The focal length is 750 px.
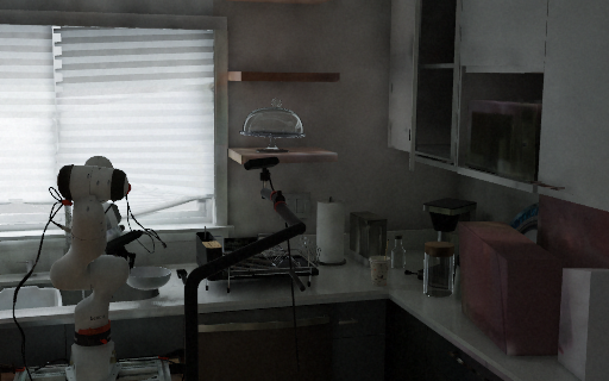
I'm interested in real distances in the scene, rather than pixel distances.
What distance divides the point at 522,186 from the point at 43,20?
6.726ft

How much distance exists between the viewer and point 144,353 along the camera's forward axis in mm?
2833

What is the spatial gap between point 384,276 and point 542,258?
87.3 centimetres

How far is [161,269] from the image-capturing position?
2988 millimetres

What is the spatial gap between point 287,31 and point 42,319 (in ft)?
5.438

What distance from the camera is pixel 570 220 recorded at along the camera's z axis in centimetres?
251.1

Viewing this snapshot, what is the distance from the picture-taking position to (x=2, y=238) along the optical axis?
3.180m

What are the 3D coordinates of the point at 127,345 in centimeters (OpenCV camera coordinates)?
(-66.6, 58.5, 281.0)

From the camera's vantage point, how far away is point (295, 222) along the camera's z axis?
2.310 metres

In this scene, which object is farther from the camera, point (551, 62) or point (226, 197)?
point (226, 197)

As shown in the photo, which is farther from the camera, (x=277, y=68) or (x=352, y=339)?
(x=277, y=68)

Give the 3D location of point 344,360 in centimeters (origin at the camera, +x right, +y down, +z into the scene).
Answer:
(16.4, 69.9, 307.6)

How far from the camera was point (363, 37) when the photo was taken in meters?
3.546

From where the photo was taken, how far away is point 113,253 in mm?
2805

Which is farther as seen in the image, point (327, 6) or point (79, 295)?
point (327, 6)

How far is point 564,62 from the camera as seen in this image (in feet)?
7.425

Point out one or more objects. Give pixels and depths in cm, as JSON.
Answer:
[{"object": "cake stand", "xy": [271, 137], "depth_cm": 328.4}, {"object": "cake dome", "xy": [292, 123], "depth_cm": 319.2}, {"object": "paper towel roll", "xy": [330, 225], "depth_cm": 340.8}, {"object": "dull red container", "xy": [506, 306], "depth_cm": 232.9}, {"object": "glass jar", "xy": [438, 269], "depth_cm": 293.0}, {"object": "white bowl", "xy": [139, 274], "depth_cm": 298.1}]

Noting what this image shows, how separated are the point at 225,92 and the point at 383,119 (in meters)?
0.793
